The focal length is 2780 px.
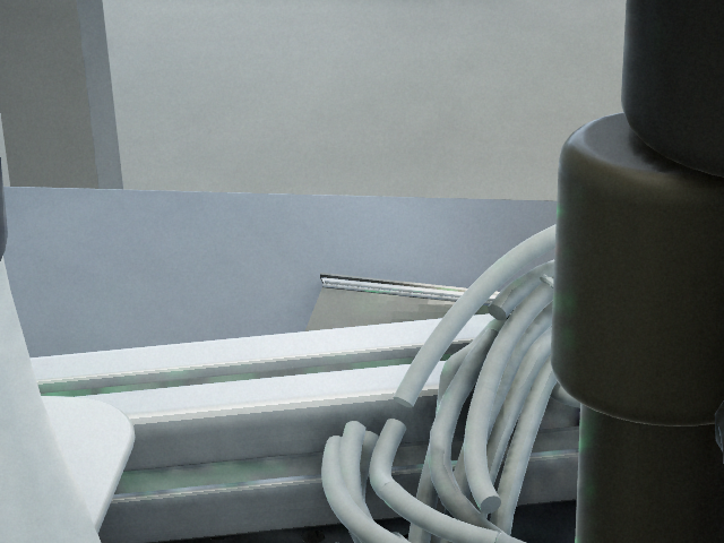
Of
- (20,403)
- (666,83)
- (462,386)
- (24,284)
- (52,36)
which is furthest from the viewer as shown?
(52,36)

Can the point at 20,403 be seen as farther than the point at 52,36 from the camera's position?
No

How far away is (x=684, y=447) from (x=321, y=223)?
1.988ft

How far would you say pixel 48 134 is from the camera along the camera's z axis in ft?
6.80

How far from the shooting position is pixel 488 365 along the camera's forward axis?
0.70 m

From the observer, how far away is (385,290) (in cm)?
83.9

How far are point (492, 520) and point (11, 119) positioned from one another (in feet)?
4.66

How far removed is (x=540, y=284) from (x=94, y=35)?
1377 mm

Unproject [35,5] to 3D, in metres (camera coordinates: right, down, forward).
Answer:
(-0.237, -0.194, 2.022)

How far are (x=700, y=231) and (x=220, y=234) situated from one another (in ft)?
2.03

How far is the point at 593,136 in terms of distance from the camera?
31.2 cm

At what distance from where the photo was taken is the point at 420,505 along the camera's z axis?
67.6 cm

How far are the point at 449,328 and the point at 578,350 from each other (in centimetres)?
38.9

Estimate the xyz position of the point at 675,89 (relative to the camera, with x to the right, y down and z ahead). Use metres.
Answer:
(0.033, -0.019, 0.295)

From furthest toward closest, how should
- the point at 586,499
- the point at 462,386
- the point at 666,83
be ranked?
the point at 462,386
the point at 586,499
the point at 666,83

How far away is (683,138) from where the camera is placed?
297 millimetres

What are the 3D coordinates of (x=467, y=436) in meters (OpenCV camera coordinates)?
(0.026, 0.041, 0.692)

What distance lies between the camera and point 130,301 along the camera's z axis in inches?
34.55

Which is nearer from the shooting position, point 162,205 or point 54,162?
point 162,205

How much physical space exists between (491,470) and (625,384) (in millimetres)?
392

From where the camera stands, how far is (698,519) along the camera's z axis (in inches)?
12.54

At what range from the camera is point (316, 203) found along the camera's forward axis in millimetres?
931

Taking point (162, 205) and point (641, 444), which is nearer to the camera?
point (641, 444)
